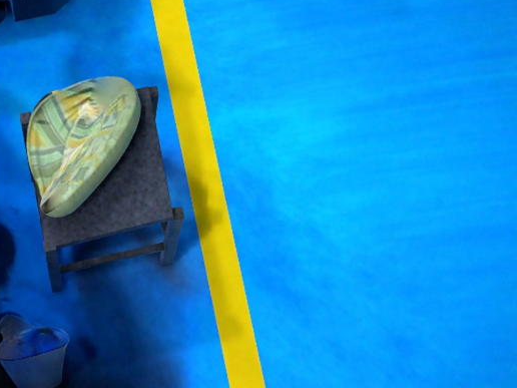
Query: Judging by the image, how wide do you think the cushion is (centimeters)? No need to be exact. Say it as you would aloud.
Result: thirty-nine centimetres
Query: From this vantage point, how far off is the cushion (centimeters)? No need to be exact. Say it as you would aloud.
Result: four hundred thirty-three centimetres
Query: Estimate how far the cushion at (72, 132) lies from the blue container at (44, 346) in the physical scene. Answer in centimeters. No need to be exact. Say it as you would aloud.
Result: sixty centimetres
